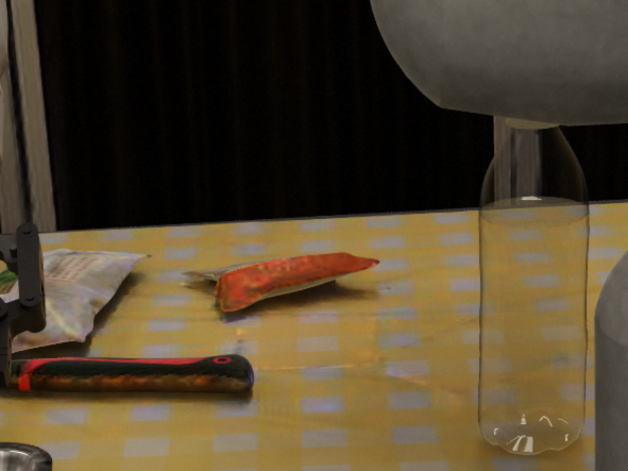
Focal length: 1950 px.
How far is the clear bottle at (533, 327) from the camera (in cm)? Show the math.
Real size ≈ 18.8 cm
Edge pixels: (533, 129), (533, 454)
Size in pixels = 454 - 129 = 325 px
Depth = focal length * real size / size in pixels = 1950 * 18.8 / 325 = 112.8 cm
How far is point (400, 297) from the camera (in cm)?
139.5
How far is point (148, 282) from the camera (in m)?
1.461
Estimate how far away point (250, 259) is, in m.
1.499
